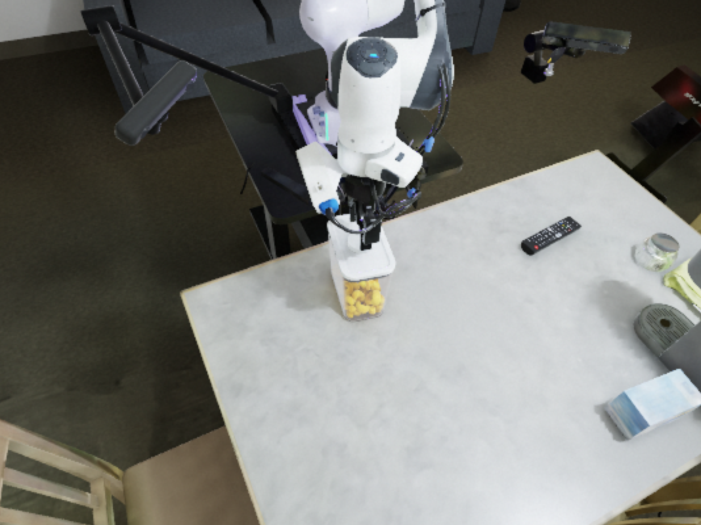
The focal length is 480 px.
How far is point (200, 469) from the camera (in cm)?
111.7
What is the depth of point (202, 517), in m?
1.057
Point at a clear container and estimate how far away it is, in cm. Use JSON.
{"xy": [370, 293], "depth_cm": 93.5}
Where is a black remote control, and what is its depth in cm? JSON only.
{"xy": [548, 236], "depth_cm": 114.2}
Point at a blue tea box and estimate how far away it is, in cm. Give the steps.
Pixel: (645, 406)
Endpoints: (646, 382), (664, 425)
Apparent size = √((664 - 646)² + (425 - 382)²) = 47 px
Actual size ≈ 8.7 cm
Depth = focal length · actual size / apparent size = 480 · 8.7 / 47 = 88.9 cm
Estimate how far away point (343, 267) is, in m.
0.893
